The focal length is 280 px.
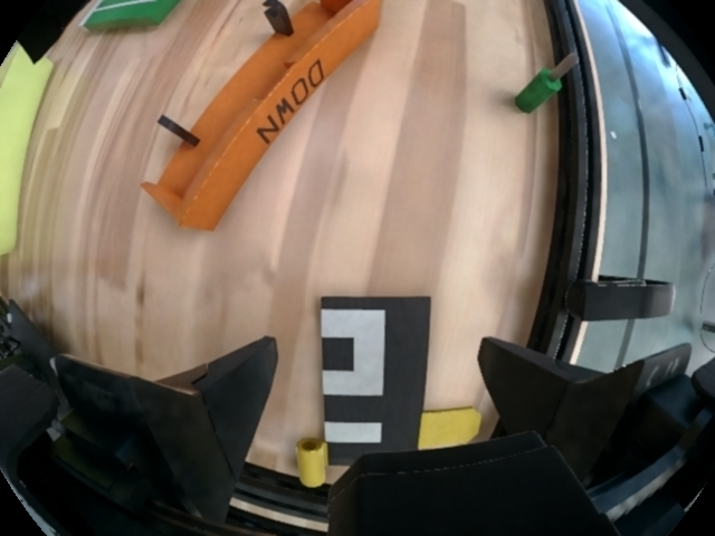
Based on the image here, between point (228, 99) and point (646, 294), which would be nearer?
point (646, 294)

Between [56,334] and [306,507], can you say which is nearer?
[306,507]

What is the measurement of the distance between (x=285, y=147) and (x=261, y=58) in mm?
63

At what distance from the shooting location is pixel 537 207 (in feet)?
0.424

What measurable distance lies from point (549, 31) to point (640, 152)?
64.05 inches

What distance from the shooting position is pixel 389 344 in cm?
12.9

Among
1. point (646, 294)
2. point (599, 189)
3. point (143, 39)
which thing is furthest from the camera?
point (143, 39)

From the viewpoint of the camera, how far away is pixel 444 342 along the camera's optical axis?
0.133 m

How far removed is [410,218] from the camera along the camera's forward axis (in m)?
0.131

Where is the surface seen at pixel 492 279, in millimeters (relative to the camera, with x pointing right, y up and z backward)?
(68, -6, -132)

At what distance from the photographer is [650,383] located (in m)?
0.033

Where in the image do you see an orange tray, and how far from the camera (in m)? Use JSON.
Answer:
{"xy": [250, 95], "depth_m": 0.126}

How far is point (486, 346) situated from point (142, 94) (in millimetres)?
253

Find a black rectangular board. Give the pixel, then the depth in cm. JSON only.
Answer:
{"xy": [362, 374], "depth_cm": 13.0}

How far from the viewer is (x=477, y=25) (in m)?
0.124

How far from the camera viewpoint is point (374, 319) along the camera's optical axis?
129mm

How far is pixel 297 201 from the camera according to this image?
0.132 meters

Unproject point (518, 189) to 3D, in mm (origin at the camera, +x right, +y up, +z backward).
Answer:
(85, 42, -129)

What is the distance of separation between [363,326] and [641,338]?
5.657ft
